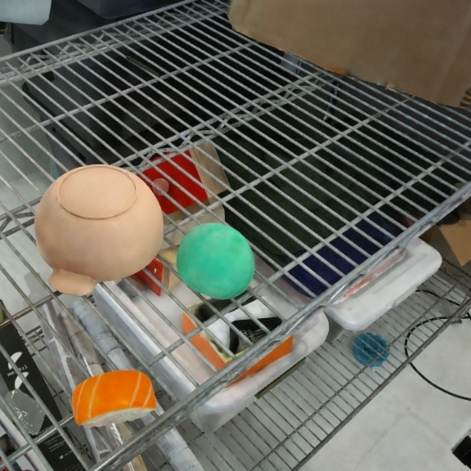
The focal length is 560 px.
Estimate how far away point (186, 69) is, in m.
0.78
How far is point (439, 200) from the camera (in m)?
1.18
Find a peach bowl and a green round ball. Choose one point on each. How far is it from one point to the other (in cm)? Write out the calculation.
Peach bowl: pixel (96, 245), depth ~ 47.1 cm
Green round ball: pixel (228, 259), depth ~ 44.7 cm
Gap across the image ~ 10.9 cm
Depth gap = 47.1 - 44.7 = 2.4 cm
Distance = sqrt(gap across the image**2 + depth gap**2) = sqrt(10.9**2 + 2.4**2) = 11.2 cm
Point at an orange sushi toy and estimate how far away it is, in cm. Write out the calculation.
Position in the image: (132, 394)
Edges: (72, 406), (152, 389)
Size in pixels = sqrt((152 - 72)**2 + (406 - 389)**2) = 82 px
Real size ~ 5.7 cm
Distance = focal length * real size / size in pixels = 560 * 5.7 / 82 = 38.9 cm
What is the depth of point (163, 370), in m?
1.01
